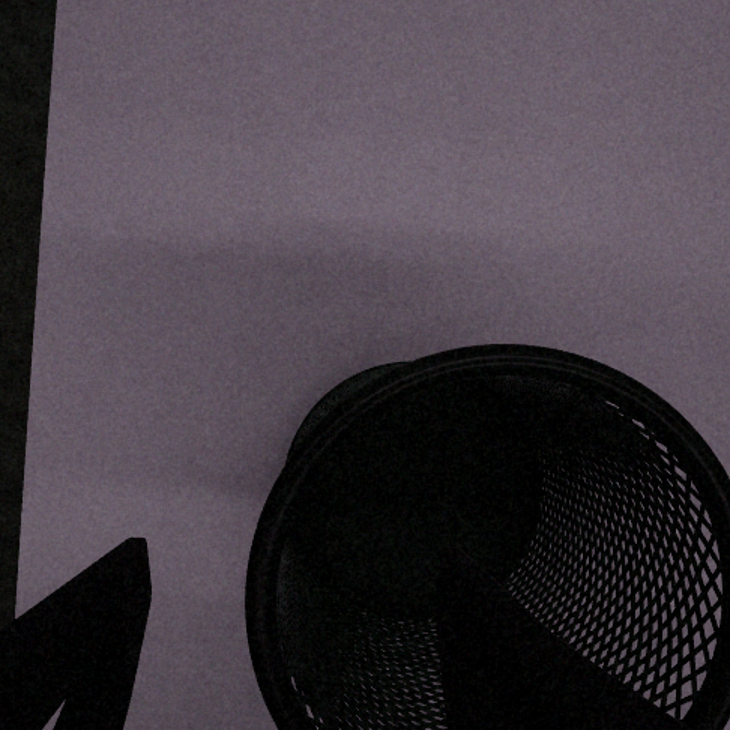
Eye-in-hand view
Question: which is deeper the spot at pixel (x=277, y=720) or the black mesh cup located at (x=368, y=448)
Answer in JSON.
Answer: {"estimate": "black mesh cup located at (x=368, y=448)"}

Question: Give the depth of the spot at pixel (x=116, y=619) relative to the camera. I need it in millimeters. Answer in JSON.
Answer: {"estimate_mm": 91}

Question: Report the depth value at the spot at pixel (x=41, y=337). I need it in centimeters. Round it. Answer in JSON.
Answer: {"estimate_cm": 19}

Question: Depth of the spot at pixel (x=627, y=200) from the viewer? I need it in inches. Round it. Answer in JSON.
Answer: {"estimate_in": 8}

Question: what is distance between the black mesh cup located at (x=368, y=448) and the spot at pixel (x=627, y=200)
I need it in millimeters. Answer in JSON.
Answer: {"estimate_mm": 117}

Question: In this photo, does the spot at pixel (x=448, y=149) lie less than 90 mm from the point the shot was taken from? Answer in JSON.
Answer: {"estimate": false}

